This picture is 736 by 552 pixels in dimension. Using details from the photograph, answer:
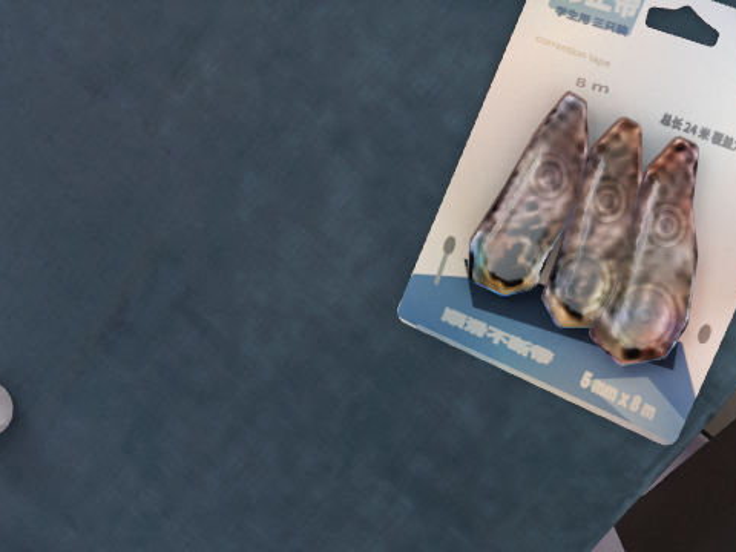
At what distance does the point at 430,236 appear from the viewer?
0.385m

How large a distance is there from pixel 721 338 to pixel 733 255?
0.109ft

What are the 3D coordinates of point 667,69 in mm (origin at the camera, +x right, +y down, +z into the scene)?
(121, -83, 371)

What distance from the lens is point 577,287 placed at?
1.187ft

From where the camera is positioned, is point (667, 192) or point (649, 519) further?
point (649, 519)

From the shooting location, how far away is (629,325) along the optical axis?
0.359 meters

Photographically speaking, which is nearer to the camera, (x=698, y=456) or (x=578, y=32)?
(x=578, y=32)

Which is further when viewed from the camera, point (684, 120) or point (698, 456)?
point (698, 456)

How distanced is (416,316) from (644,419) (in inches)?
3.98

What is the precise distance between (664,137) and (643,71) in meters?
0.028

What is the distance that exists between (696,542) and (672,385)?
216mm

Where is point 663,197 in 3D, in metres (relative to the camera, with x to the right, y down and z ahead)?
(0.115, -0.031, 0.357)

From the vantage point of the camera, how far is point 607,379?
1.224ft

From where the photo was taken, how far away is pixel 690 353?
36.8cm

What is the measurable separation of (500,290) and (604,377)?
0.056 meters

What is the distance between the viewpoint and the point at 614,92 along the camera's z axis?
0.375 metres

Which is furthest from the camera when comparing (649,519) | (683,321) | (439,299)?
(649,519)

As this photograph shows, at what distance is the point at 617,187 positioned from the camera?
1.182 ft

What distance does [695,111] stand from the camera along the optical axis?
37.0 cm

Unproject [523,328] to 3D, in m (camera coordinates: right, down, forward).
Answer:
(0.064, 0.022, 0.379)

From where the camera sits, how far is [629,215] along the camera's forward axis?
360 millimetres

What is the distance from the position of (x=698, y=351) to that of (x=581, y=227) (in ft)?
0.226

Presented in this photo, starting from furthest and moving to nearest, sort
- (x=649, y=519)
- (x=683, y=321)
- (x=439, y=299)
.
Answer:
(x=649, y=519) → (x=439, y=299) → (x=683, y=321)
